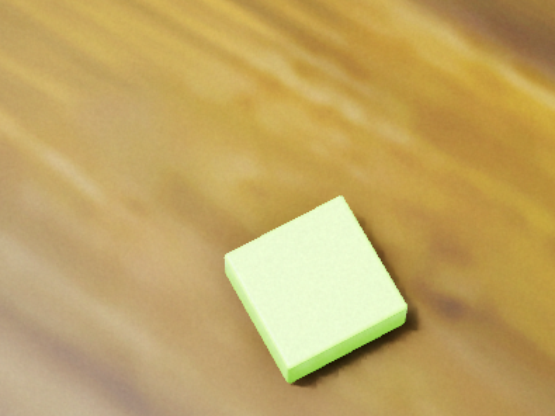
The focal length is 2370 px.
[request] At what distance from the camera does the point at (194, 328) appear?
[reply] 48.0cm.
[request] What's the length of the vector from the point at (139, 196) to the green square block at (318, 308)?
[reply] 4.7cm.
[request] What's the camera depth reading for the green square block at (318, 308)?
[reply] 47.0cm.
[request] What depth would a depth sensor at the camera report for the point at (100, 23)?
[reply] 50.3cm.
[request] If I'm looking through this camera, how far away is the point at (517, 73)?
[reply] 49.9cm.
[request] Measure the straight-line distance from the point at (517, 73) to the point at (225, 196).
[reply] 6.7cm.
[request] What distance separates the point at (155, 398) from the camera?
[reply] 47.5cm.
